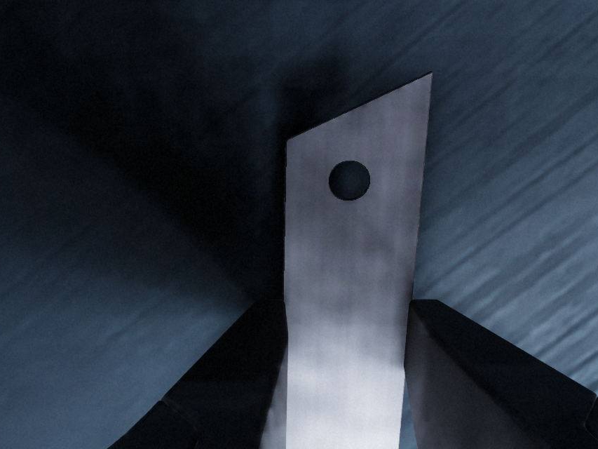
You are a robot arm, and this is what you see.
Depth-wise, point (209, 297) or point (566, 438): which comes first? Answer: Point (566, 438).
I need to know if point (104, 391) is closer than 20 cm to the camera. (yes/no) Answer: Yes.
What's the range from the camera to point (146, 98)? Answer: 10.4 cm.
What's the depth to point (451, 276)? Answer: 11.7 cm.
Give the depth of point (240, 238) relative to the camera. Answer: 11.3 cm.
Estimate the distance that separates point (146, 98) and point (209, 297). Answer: 3.1 cm.
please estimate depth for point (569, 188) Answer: 11.3 cm.
